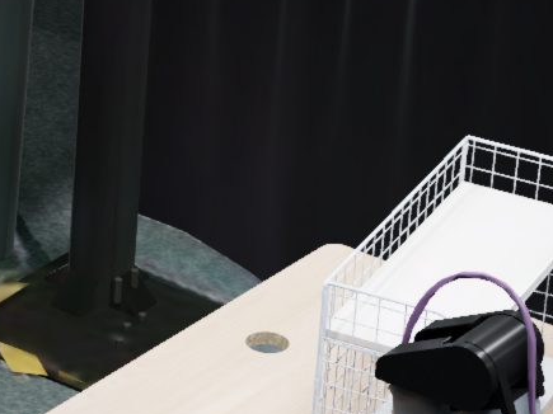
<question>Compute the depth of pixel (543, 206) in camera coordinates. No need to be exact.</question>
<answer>3.8 m</answer>
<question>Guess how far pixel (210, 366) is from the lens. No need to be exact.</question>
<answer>3.9 m</answer>
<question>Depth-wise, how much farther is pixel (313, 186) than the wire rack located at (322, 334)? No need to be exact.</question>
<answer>1.8 m</answer>
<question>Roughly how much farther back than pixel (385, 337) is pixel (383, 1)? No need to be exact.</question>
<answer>1.6 m</answer>
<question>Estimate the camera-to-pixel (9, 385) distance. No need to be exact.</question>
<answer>5.1 m</answer>
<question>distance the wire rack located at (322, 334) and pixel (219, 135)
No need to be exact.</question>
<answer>1.9 m</answer>
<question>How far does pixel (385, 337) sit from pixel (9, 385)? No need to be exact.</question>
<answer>1.7 m</answer>
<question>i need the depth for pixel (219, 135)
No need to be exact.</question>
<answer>5.5 m</answer>
